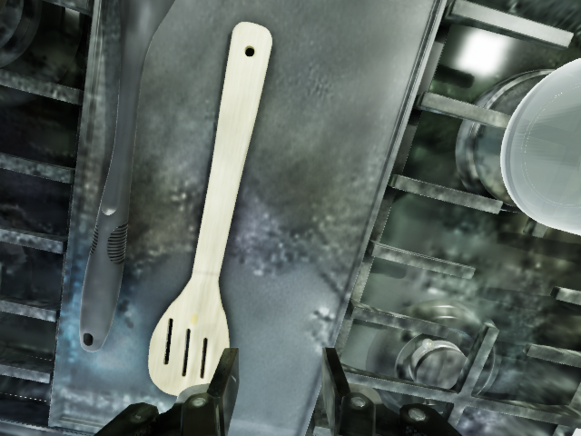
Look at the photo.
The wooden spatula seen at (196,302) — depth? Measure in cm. approximately 24.2 cm
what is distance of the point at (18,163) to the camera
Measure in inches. approximately 8.4 in
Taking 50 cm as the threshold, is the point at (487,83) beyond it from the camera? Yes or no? no
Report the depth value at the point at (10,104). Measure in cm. approximately 25.1 cm
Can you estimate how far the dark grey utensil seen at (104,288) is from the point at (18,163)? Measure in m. approximately 0.110 m
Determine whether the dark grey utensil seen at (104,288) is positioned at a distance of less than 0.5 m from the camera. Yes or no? yes
